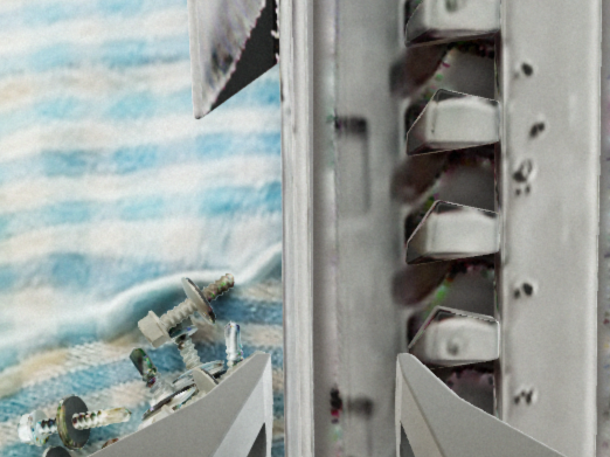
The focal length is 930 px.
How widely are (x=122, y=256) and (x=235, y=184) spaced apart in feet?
0.110

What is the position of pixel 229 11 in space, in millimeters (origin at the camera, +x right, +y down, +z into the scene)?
(-15, -43, 185)

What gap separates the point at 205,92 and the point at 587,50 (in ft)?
0.273

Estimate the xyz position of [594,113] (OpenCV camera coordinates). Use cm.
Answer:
(6.3, -2.5, 20.0)

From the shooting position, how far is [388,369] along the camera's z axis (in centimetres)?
21.2

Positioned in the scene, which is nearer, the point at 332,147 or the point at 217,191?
the point at 332,147

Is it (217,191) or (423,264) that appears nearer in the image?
(423,264)

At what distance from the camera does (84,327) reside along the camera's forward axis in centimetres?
23.1

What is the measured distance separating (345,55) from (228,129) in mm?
40

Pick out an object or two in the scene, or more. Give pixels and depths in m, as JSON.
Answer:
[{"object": "roofing screw", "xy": [30, 428], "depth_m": 0.228}]

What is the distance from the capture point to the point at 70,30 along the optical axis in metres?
0.235

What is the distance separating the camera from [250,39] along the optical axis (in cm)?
19.1

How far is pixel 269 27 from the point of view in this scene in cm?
19.6

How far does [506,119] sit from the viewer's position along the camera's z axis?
20.0 centimetres

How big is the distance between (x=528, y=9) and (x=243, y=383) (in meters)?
0.104

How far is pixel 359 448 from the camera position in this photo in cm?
21.3

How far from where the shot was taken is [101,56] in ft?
0.769

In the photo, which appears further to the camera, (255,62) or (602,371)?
(602,371)
